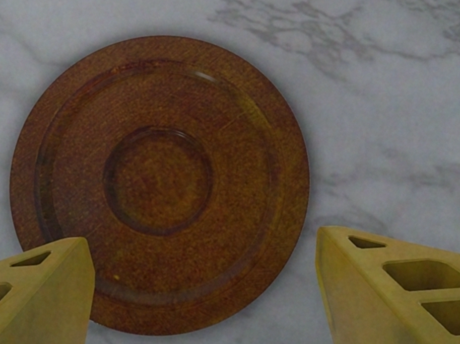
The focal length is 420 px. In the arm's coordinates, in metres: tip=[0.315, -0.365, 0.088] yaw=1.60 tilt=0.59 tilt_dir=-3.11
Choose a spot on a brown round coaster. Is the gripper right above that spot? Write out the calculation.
Brown round coaster: at (156, 161)
Where the gripper would land: (209, 212)
Gap right in the picture ≈ -0.018 m
Gap up in the picture ≈ 0.020 m
Picture right, in the arm's axes = (cos(yaw), sin(yaw)) = (cos(1.60), sin(1.60)) = (-0.029, 1.000)
Picture up, in the arm's axes = (-sin(yaw), cos(yaw)) = (-1.000, -0.029)
Move = gap right × picture right + gap up × picture up = -0.018 × (-0.029, 1.000) + 0.020 × (-1.000, -0.029) = (-0.019, -0.019) m
New position = tip + move = (0.315, -0.365) + (-0.019, -0.019) = (0.296, -0.384) m
Distance to move = √((-0.019)² + (-0.019)²) = 0.027 m
Lined up (within 0.02 m)? 0.027 ≥ 0.02, so no
